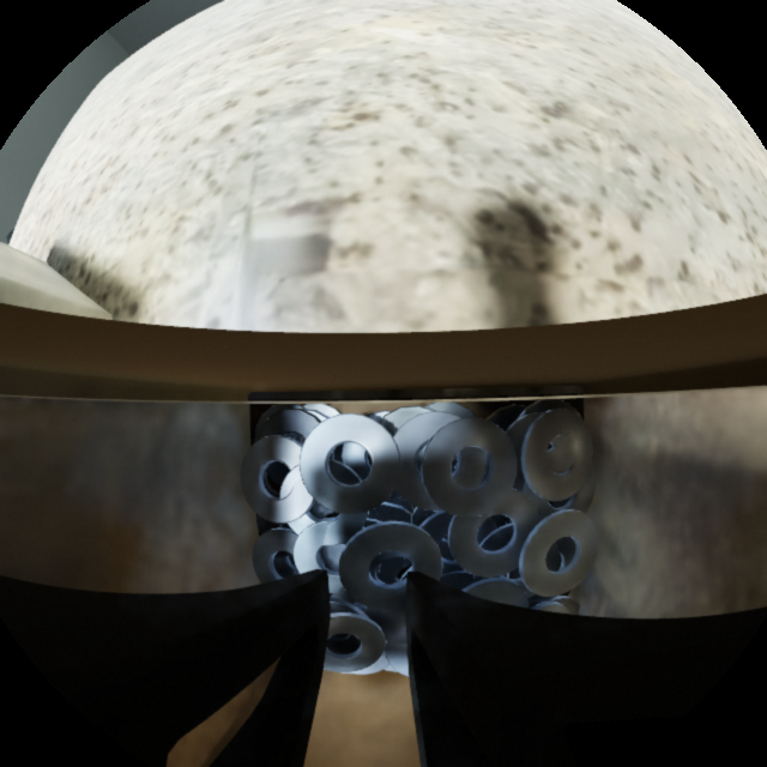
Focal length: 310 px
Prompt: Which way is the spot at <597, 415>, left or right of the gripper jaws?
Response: right

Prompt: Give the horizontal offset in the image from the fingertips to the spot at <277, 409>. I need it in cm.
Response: 2.8 cm to the left

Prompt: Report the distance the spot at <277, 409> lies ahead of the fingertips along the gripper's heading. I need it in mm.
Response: ~23 mm

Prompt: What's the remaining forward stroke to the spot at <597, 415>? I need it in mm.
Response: ~6 mm

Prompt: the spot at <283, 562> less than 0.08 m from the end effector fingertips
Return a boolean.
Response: true

